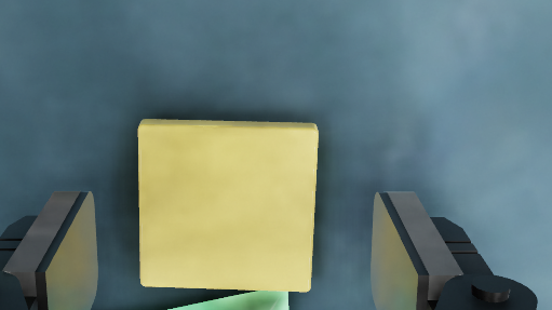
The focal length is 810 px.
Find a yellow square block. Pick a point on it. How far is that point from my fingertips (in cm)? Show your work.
Where the fingertips would meet: at (232, 244), depth ≈ 15.4 cm
Yellow square block: at (191, 236), depth ≈ 16.6 cm
Forward = object depth - fingertip depth = 16.6 - 15.4 = 1.2 cm
Right of the fingertips ≈ -0.8 cm
Down from the fingertips ≈ 0.0 cm
Distance = √(forward² + right² + down²) = √(1.2² + (-0.8)² + 0.0²) = 1.4 cm
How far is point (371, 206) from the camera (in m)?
0.167
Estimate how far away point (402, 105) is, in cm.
16.1
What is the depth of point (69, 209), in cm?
14.4
